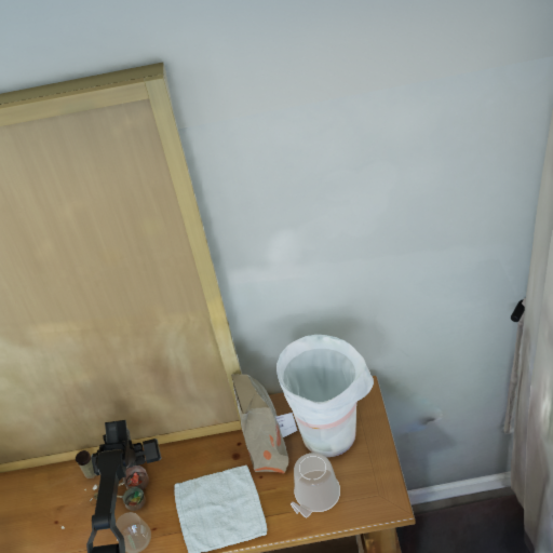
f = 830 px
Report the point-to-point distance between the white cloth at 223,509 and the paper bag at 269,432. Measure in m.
0.26 metres
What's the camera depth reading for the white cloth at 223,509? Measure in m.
2.33 metres
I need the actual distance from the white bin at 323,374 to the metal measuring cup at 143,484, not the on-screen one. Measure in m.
0.61 metres
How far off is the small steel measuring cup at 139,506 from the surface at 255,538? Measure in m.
0.35 metres
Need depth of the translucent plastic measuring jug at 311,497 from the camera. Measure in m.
2.26 metres
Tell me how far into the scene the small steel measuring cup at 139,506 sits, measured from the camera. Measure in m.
2.37 metres
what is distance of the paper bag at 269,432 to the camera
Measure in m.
2.30 metres
